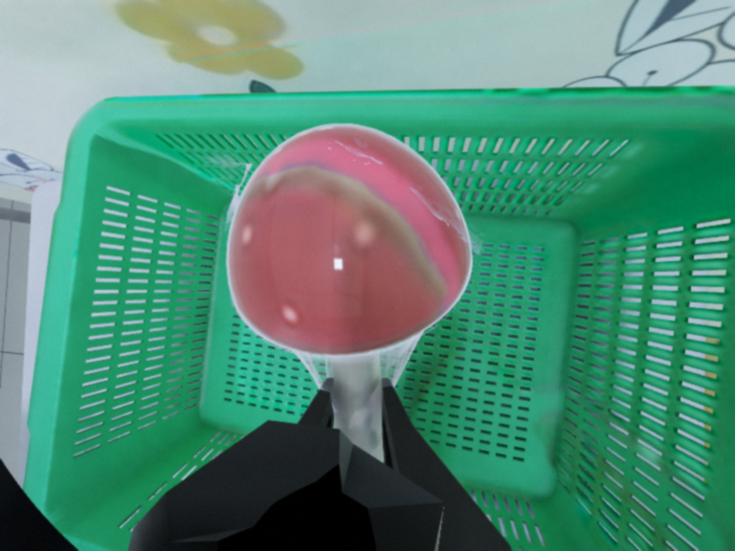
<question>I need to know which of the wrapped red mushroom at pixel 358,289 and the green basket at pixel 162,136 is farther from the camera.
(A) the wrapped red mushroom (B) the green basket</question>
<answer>B</answer>
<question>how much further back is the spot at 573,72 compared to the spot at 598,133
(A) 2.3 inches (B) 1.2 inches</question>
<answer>A</answer>
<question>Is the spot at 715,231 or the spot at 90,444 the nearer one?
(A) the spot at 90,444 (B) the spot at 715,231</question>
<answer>B</answer>
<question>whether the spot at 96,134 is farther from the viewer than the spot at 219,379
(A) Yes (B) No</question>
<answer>B</answer>
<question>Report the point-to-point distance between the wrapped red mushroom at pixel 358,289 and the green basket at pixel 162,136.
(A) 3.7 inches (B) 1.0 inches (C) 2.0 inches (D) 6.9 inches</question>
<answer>D</answer>
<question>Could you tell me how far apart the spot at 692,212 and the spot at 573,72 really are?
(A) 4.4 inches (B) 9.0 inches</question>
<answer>A</answer>
